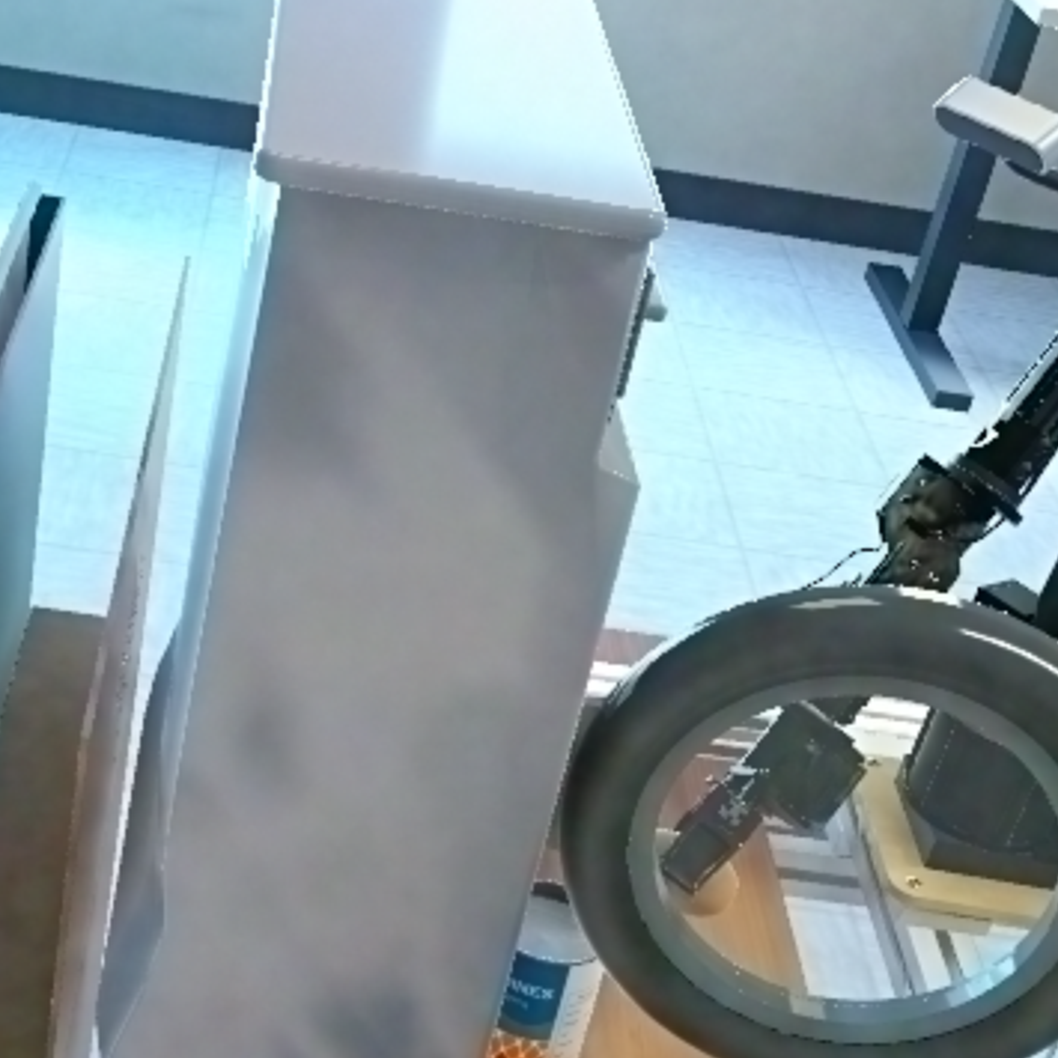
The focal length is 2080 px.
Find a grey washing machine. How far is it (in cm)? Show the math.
Position in the image: (332, 886)
Edges: (197, 498), (616, 574)
Size in the image = √((616 - 197)² + (574 - 498)²) = 426 px
Physical size ≈ 16.6 cm
Distance = focal length · physical size / size in the image = 2080 · 16.6 / 426 = 81.1 cm
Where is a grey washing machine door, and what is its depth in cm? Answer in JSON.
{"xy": [719, 853], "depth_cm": 89.7}
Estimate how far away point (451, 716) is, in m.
0.82
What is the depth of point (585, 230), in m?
0.71
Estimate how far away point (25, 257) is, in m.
1.53
